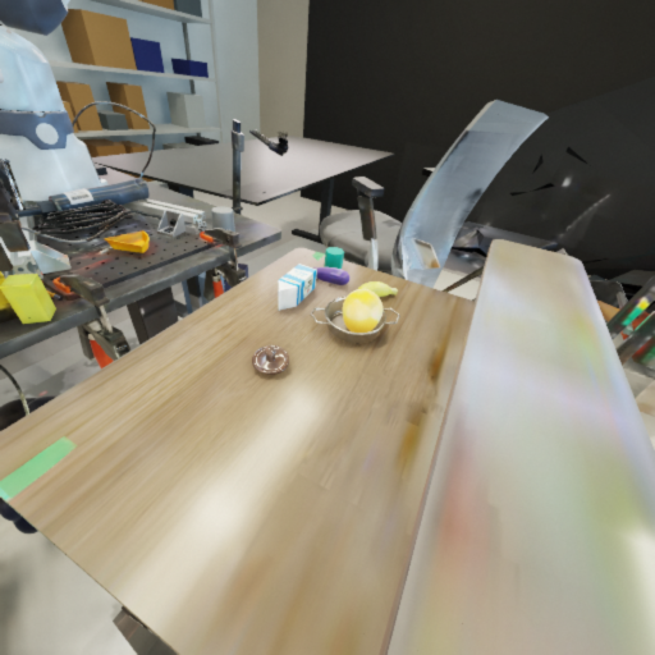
1. Next: depth of the yellow wedge tray seen at <134, 242> minus depth of the yellow fruit seen at <360, 310>. Answer in a sentence.
How much farther the yellow wedge tray seen at <134, 242> is than the yellow fruit seen at <360, 310> from the camera: 135 millimetres.
2. Does the silver pot seen at <335, 311> lie beyond 1100 millimetres of the camera? Write 1 for yes and 0 for no.
0
3. From this vantage point, how far off is the yellow block seen at <22, 287>? Answer in a sentence.
The yellow block seen at <22, 287> has a depth from the camera of 392 millimetres.
4. Check if the spot at pixel <355, 257> is closer to camera than the spot at pixel <27, 626>. Write 1 for yes and 0 for no.
0
5. The spot at pixel <55, 192> is how far from the camera? Answer in a sentence.
The spot at pixel <55, 192> is at a depth of 591 millimetres.
